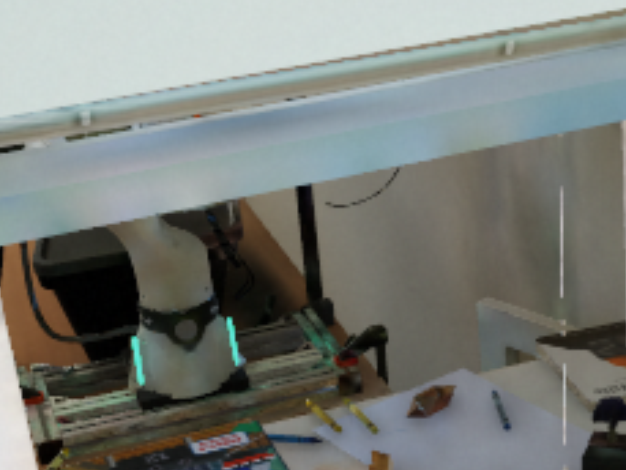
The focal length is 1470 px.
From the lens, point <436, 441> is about 158 centimetres away.
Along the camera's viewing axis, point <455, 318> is 314 centimetres out.
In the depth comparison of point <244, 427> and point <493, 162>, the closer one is point <244, 427>.
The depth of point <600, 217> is 234 centimetres.
